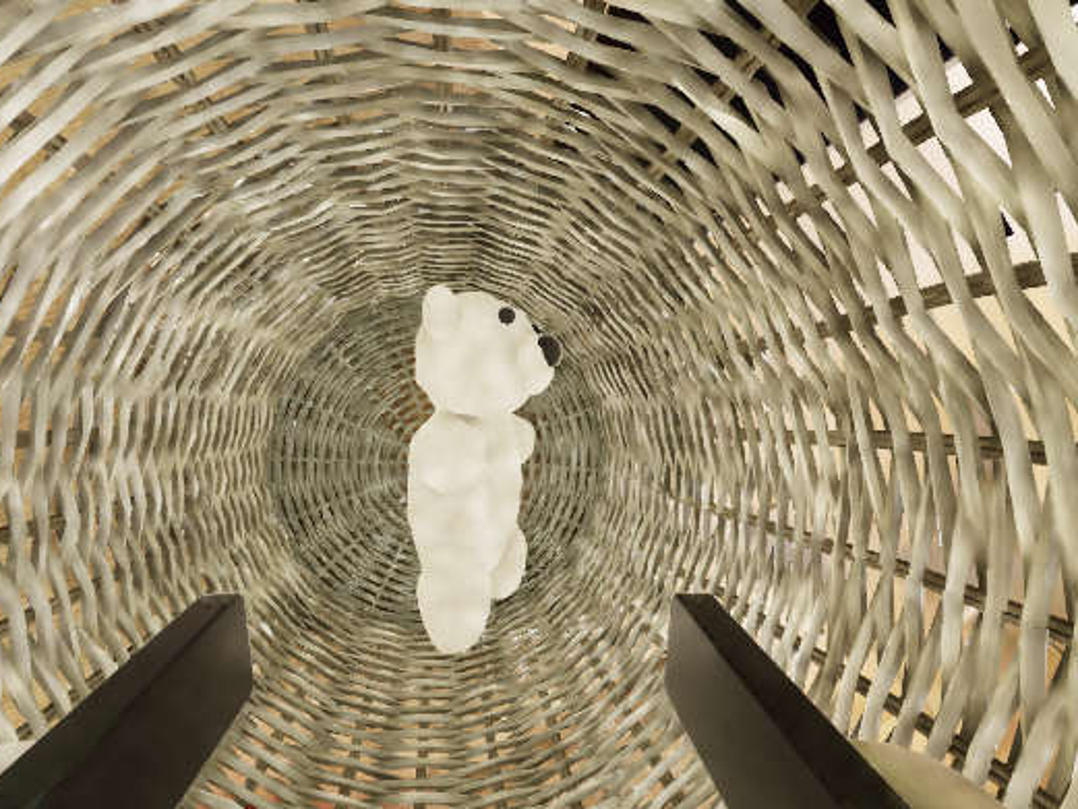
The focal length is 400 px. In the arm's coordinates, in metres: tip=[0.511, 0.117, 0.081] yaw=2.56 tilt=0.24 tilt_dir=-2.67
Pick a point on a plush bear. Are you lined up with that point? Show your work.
Plush bear: at (478, 543)
Going straight down, the gripper lands at: (449, 534)
Offset right in the image ≈ 0.011 m
Offset up in the image ≈ -0.005 m
Image right, in the arm's axes = (cos(yaw), sin(yaw)) = (cos(2.56), sin(2.56)) = (-0.836, 0.549)
Image up, in the arm's axes = (-sin(yaw), cos(yaw)) = (-0.549, -0.836)
Move = offset right × image right + offset up × image up = 0.011 × (-0.836, 0.549) + (-0.005) × (-0.549, -0.836) = (-0.006, 0.010) m
Target = tip + move = (0.511, 0.117) + (-0.006, 0.010) = (0.505, 0.127) m
Distance to move = √((-0.006)² + 0.010²) = 0.012 m
Lined up (within 0.02 m)? 0.012 < 0.02, so yes
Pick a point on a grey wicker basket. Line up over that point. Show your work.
Grey wicker basket: at (650, 400)
Going straight down, the gripper lands at: (449, 534)
Offset right in the image ≈ 0.086 m
Offset up in the image ≈ 0.049 m
Image right, in the arm's axes = (cos(yaw), sin(yaw)) = (cos(2.56), sin(2.56)) = (-0.836, 0.549)
Image up, in the arm's axes = (-sin(yaw), cos(yaw)) = (-0.549, -0.836)
Move = offset right × image right + offset up × image up = 0.086 × (-0.836, 0.549) + 0.049 × (-0.549, -0.836) = (-0.099, 0.006) m
Target = tip + move = (0.511, 0.117) + (-0.099, 0.006) = (0.412, 0.123) m
Distance to move = √((-0.099)² + 0.006²) = 0.099 m
Already lined up (within 0.02 m)? 0.099 ≥ 0.02, so no
